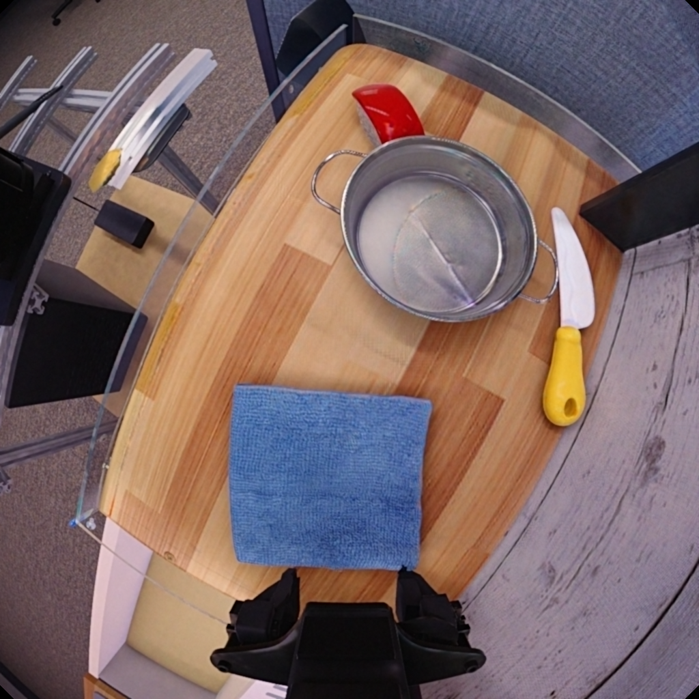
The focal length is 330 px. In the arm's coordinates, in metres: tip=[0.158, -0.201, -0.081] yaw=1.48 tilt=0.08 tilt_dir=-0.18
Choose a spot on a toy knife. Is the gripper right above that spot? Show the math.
Toy knife: pixel (568, 376)
Spot straight below the gripper: (348, 564)
Error right in the image ≈ 0.121 m
Error up in the image ≈ 0.104 m
Image right, in the arm's axes = (cos(yaw), sin(yaw)) = (cos(1.48), sin(1.48)) = (0.091, 0.996)
Image up, in the arm's axes = (-sin(yaw), cos(yaw)) = (-0.996, 0.091)
Move = error right * image right + error up * image up = 0.121 * (0.091, 0.996) + 0.104 * (-0.996, 0.091) = (-0.093, 0.130) m
New position = tip + move = (0.158, -0.201) + (-0.093, 0.130) = (0.065, -0.071) m
Length of the move = sqrt((-0.093)^2 + 0.130^2) = 0.160 m
Lined up (within 0.02 m)? 0.160 >= 0.02, so no
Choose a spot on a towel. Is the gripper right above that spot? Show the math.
Towel: pixel (293, 488)
Spot straight below the gripper: (348, 564)
Error right in the image ≈ -0.028 m
Error up in the image ≈ 0.048 m
Image right, in the arm's axes = (cos(yaw), sin(yaw)) = (cos(1.48), sin(1.48)) = (0.091, 0.996)
Image up, in the arm's axes = (-sin(yaw), cos(yaw)) = (-0.996, 0.091)
Move = error right * image right + error up * image up = -0.028 * (0.091, 0.996) + 0.048 * (-0.996, 0.091) = (-0.050, -0.024) m
New position = tip + move = (0.158, -0.201) + (-0.050, -0.024) = (0.108, -0.225) m
Length of the move = sqrt((-0.050)^2 + (-0.024)^2) = 0.055 m
Lined up (within 0.02 m)? 0.055 >= 0.02, so no
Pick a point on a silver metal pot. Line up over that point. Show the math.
Silver metal pot: pixel (427, 246)
Spot straight below the gripper: (348, 564)
Error right in the image ≈ 0.042 m
Error up in the image ≈ 0.176 m
Image right, in the arm's axes = (cos(yaw), sin(yaw)) = (cos(1.48), sin(1.48)) = (0.091, 0.996)
Image up, in the arm's axes = (-sin(yaw), cos(yaw)) = (-0.996, 0.091)
Move = error right * image right + error up * image up = 0.042 * (0.091, 0.996) + 0.176 * (-0.996, 0.091) = (-0.171, 0.058) m
New position = tip + move = (0.158, -0.201) + (-0.171, 0.058) = (-0.013, -0.143) m
Length of the move = sqrt((-0.171)^2 + 0.058^2) = 0.181 m
Lined up before moving (within 0.02 m)? 0.181 >= 0.02, so no
